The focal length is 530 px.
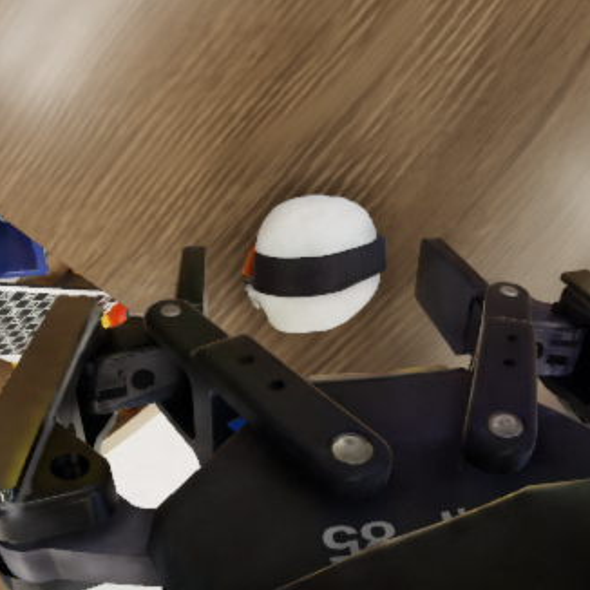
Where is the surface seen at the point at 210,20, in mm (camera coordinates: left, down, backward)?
(25, -86, -150)

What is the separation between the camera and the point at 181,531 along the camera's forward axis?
0.224 ft

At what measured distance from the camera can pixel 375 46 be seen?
16.2 centimetres

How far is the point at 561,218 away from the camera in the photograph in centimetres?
20.4

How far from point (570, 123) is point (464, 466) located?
0.16m

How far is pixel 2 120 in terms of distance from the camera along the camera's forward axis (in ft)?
0.51

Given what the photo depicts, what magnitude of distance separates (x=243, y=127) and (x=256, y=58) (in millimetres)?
23

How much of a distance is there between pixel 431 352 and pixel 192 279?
0.413ft

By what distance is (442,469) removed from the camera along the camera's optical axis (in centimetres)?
8.0

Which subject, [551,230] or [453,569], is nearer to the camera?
[453,569]

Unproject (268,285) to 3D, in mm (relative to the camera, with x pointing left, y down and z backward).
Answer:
(8, -3, -165)

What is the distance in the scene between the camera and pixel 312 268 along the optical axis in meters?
0.16

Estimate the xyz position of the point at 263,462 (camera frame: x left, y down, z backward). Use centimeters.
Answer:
(0.4, 2.7, -8.1)

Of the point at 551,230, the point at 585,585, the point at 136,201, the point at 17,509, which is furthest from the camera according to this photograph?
the point at 551,230

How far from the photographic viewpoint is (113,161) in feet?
0.55

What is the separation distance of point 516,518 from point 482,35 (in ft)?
0.56

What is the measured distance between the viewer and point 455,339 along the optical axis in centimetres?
14.7

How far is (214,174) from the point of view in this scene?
0.17m

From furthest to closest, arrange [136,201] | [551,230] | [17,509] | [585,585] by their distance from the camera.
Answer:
[551,230]
[136,201]
[17,509]
[585,585]

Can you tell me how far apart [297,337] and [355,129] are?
0.273 ft

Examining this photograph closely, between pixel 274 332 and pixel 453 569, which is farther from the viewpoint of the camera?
pixel 274 332

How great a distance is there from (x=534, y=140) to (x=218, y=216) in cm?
12.4

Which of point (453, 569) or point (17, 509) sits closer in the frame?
point (453, 569)
